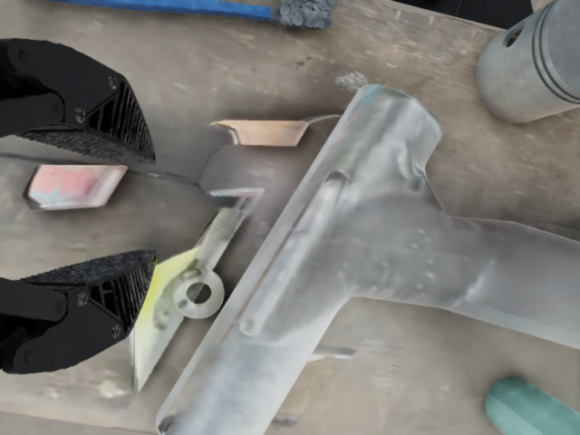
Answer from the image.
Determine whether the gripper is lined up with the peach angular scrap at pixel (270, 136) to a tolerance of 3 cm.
No
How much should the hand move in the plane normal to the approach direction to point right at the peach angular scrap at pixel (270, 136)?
Right: 5.5 cm, up: 4.1 cm
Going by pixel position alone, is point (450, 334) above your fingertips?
No
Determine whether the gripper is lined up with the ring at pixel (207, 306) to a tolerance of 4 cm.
No
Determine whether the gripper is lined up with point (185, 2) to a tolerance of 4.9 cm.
No
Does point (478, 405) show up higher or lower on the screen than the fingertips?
Lower
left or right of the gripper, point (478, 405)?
Right
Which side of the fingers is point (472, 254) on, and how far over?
Right: 16.0 cm
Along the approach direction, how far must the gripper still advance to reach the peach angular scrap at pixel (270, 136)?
3.8 cm
